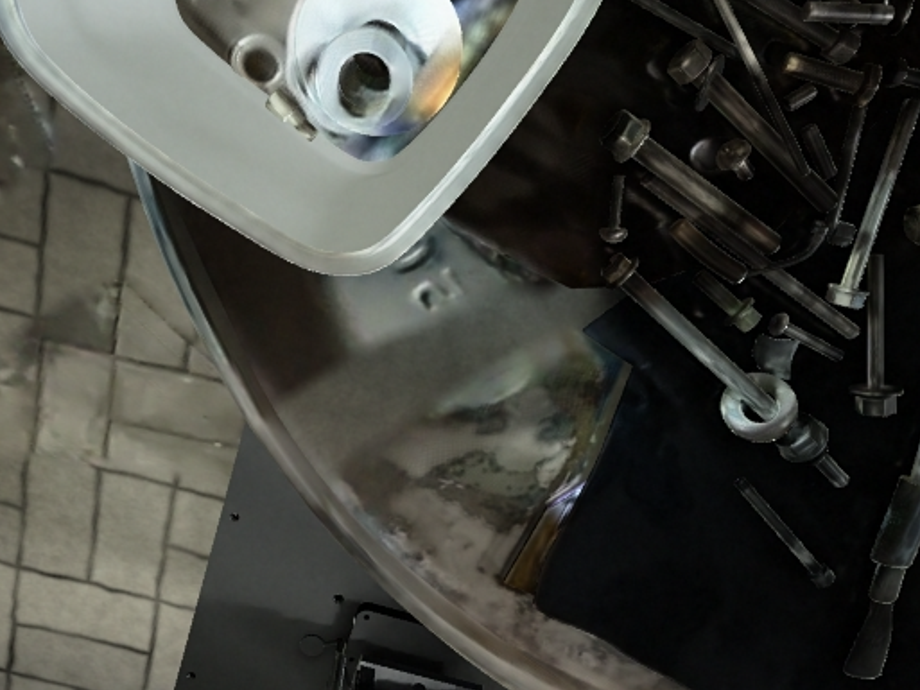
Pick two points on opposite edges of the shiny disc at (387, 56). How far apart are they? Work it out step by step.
True size ≈ 4.4 cm
Edge pixels: (294, 46), (460, 64)
Apparent size = √((460 − 294)² + (64 − 46)²) = 167 px
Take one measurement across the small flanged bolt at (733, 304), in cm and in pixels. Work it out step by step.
True size ≈ 1.9 cm
Edge pixels: (711, 276), (752, 327)
Apparent size = √((752 − 711)² + (327 − 276)²) = 65 px
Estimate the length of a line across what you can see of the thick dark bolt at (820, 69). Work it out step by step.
True size ≈ 2.5 cm
Edge pixels: (783, 57), (876, 88)
Apparent size = √((876 − 783)² + (88 − 57)²) = 98 px
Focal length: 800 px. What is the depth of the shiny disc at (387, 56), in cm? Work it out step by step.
Distance from the camera = focal length × true size ÷ apparent size = 800 × 4.4 ÷ 167 = 21.1 cm
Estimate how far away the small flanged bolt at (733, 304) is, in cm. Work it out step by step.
Distance from the camera = focal length × true size ÷ apparent size = 800 × 1.9 ÷ 65 = 23.4 cm
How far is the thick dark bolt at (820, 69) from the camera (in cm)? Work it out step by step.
Distance from the camera = focal length × true size ÷ apparent size = 800 × 2.5 ÷ 98 = 20.4 cm
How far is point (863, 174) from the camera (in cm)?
22.9
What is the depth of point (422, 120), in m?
0.214
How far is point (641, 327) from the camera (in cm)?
24.2
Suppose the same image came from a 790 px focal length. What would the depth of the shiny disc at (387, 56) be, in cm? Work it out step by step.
Distance from the camera = focal length × true size ÷ apparent size = 790 × 4.4 ÷ 167 = 20.8 cm
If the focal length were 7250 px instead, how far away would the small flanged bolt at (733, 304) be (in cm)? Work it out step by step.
Distance from the camera = focal length × true size ÷ apparent size = 7250 × 1.9 ÷ 65 = 211.9 cm
